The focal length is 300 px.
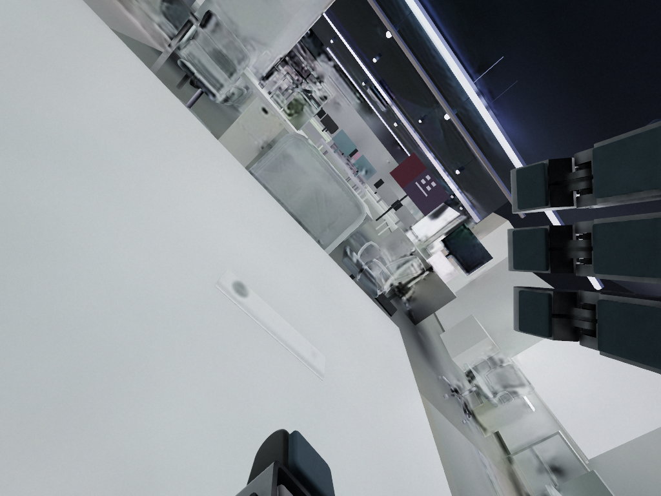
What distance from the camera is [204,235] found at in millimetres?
640

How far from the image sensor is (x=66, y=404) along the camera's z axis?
281mm

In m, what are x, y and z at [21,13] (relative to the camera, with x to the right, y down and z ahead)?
(-0.657, -0.499, 0.642)

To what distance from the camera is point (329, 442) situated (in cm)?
52.6

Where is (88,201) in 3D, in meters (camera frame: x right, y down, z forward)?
(-0.366, -0.071, 0.456)

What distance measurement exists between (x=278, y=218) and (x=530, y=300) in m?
0.962

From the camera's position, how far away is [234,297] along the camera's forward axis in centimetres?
58.0

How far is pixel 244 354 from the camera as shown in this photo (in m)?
0.504

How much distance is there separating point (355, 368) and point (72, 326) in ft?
2.017

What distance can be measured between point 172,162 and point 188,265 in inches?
13.12

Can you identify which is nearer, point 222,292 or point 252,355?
point 252,355

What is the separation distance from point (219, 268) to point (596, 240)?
58.4cm

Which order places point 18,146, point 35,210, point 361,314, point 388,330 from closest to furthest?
point 35,210 → point 18,146 → point 361,314 → point 388,330

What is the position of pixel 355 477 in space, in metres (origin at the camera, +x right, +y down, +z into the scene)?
(0.043, 0.396, 0.520)

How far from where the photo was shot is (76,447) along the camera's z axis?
26.8 centimetres

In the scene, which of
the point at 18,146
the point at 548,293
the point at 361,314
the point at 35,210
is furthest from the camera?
the point at 361,314

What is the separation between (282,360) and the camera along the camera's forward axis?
1.873 ft

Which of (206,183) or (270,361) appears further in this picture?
(206,183)

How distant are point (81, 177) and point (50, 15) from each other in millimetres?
595

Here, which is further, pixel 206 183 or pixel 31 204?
pixel 206 183

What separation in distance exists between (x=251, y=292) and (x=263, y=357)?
148 millimetres

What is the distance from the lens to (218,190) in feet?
2.738

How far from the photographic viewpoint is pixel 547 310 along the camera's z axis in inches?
5.92
